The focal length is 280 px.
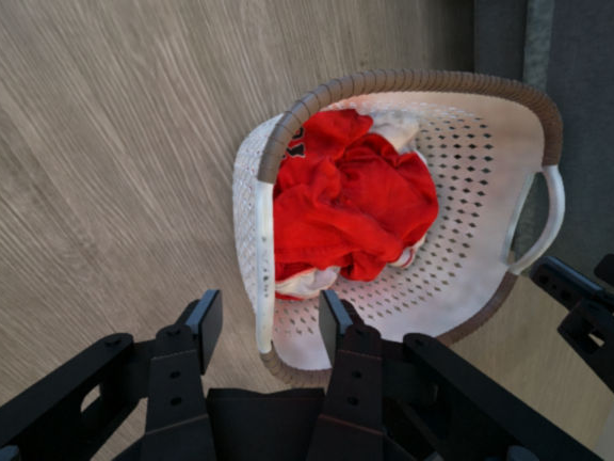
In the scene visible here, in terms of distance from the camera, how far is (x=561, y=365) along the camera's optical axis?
104.8 centimetres

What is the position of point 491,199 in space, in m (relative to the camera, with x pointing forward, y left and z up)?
(0.325, -0.195, 0.034)

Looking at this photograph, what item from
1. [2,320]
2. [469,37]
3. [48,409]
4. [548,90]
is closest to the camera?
[48,409]

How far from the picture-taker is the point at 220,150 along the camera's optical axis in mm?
272

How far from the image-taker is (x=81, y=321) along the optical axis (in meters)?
0.256

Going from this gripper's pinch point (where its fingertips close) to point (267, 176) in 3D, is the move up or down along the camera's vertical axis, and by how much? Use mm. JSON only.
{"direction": "up", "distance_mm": 69}

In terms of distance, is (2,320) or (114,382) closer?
(114,382)

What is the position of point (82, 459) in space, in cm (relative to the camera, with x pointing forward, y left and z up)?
(6.8, 6.1, -6.2)

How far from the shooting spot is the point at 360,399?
6.4 cm

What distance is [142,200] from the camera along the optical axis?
0.819 ft

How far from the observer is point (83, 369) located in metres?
0.072

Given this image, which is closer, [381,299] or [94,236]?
[94,236]

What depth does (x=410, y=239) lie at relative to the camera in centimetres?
36.9

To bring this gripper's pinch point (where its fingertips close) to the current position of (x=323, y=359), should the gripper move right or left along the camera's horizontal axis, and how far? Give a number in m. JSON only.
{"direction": "right", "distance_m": 0.032}

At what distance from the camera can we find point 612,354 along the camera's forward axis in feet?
0.534

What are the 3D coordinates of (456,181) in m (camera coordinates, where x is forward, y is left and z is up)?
(0.352, -0.172, 0.058)

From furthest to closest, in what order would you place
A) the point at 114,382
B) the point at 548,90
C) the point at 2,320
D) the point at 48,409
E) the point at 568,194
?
the point at 568,194 > the point at 548,90 > the point at 2,320 > the point at 114,382 > the point at 48,409

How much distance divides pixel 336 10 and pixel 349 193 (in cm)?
18.7

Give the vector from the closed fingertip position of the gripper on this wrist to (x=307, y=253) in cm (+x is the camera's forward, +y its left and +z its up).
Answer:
(14.4, -1.7, 1.7)

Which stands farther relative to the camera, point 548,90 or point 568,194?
point 568,194

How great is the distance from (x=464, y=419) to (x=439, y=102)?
24.0 centimetres

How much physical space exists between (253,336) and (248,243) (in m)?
0.208

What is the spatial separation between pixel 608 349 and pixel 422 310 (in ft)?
0.550

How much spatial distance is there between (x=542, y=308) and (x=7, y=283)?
1.060 m

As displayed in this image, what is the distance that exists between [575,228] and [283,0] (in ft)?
1.223

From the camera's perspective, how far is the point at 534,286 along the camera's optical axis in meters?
0.735

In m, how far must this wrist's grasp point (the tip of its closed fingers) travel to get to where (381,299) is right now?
0.231
